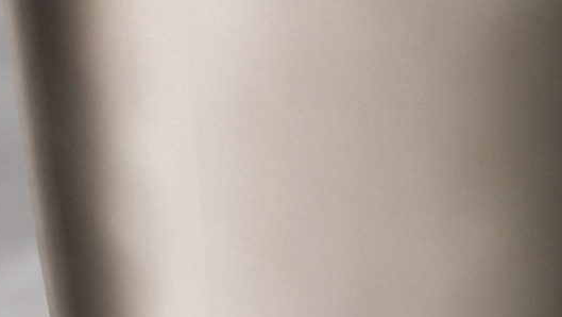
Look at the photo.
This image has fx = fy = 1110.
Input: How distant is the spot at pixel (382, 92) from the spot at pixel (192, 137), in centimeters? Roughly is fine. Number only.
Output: 1
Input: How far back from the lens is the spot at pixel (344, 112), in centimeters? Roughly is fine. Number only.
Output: 5
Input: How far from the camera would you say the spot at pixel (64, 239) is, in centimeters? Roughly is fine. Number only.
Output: 6
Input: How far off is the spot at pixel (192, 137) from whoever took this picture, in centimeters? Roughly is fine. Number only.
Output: 5
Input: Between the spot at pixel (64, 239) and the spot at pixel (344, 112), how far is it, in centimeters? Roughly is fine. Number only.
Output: 2
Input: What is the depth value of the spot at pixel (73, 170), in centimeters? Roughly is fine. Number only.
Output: 6
